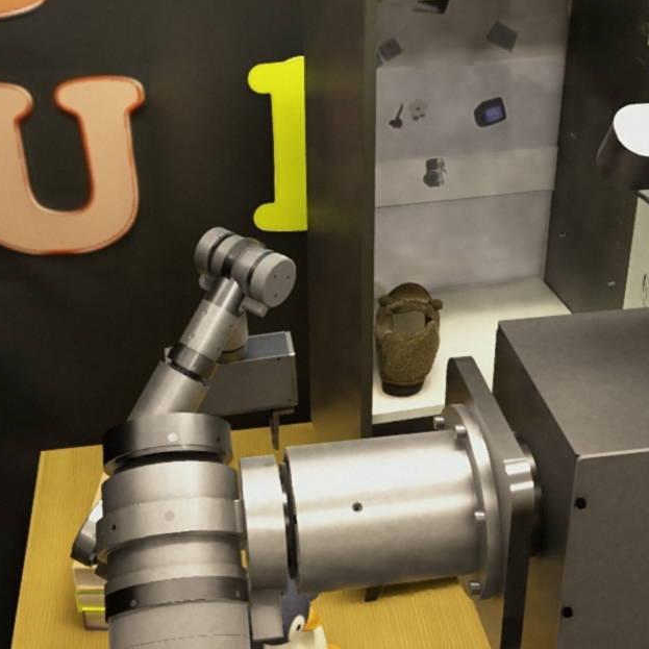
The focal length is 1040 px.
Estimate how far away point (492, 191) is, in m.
1.584
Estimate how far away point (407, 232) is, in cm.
159.0
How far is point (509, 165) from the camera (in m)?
1.569
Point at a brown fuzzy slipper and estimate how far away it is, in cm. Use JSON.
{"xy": [410, 313], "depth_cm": 155.5}
